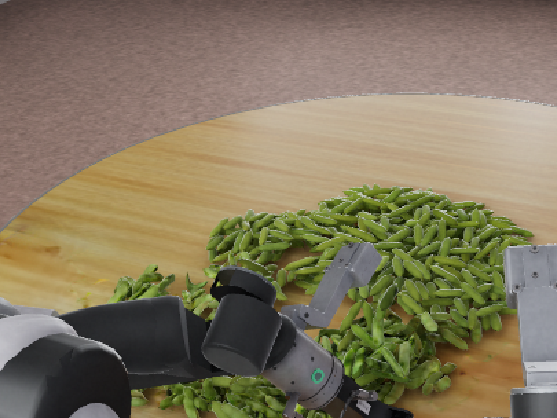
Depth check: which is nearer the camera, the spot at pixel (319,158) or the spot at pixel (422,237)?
the spot at pixel (422,237)

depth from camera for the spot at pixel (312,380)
1.04 metres

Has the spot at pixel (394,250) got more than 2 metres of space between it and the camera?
no

